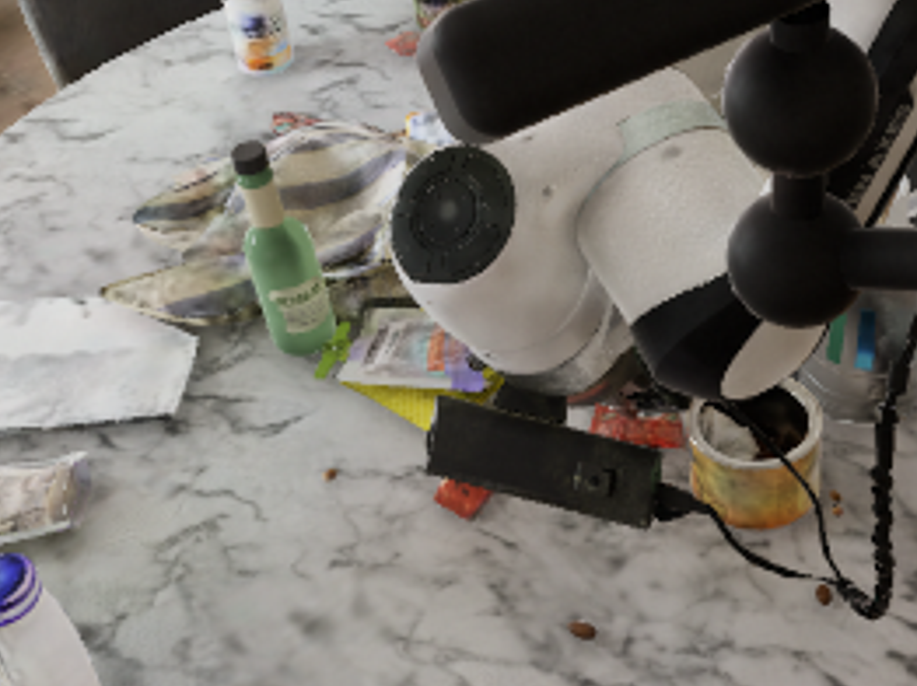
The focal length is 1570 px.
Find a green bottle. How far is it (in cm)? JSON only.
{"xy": [288, 285], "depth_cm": 111.9}
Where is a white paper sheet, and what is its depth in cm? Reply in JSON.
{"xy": [82, 355], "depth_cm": 117.3}
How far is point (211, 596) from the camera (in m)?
1.00
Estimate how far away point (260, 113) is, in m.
1.43
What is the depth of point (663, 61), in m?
0.34
